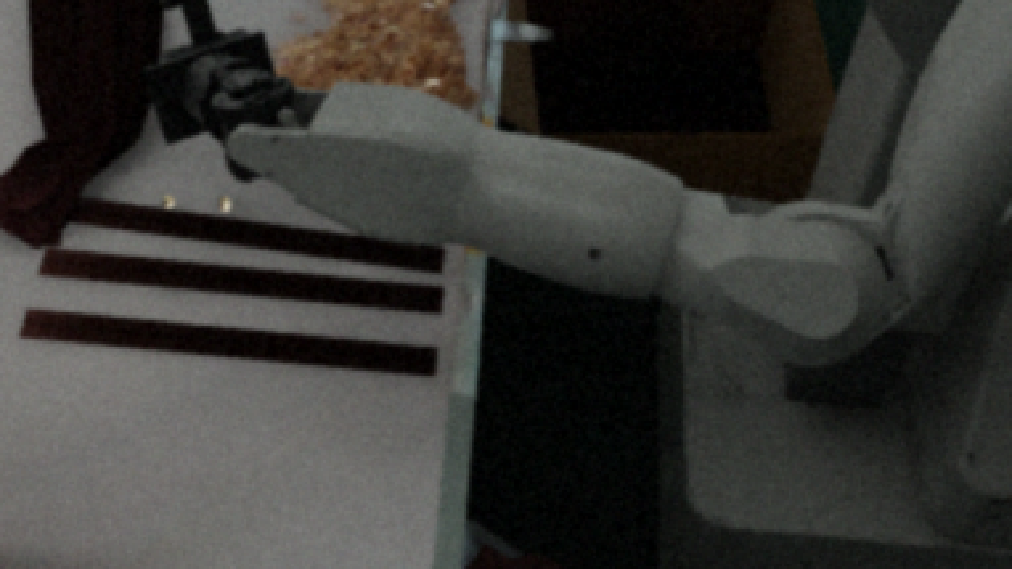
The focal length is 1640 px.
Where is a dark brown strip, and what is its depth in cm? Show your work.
Pixel: (88, 324)
Edges: (24, 322), (437, 362)
Apparent size = √((437 - 24)² + (362 - 322)²) = 415 px
Actual size ≈ 32.9 cm
Distance from the camera = focal length · actual size / apparent size = 1640 · 32.9 / 415 = 130.0 cm
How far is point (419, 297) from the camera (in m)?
1.364
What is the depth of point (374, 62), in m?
1.523
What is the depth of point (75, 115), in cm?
142.4
